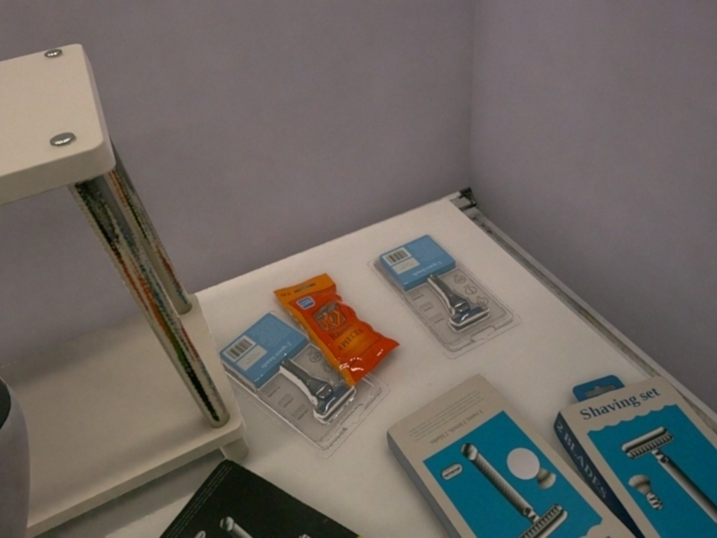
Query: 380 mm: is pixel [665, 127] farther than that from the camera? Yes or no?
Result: yes
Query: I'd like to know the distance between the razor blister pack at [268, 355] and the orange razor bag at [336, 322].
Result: 86 mm
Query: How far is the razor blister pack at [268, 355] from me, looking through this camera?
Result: 587 mm
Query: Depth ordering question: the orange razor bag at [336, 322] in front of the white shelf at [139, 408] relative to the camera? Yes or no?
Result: no
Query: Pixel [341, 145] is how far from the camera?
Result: 692 mm
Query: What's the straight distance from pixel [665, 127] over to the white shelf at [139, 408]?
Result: 559 mm
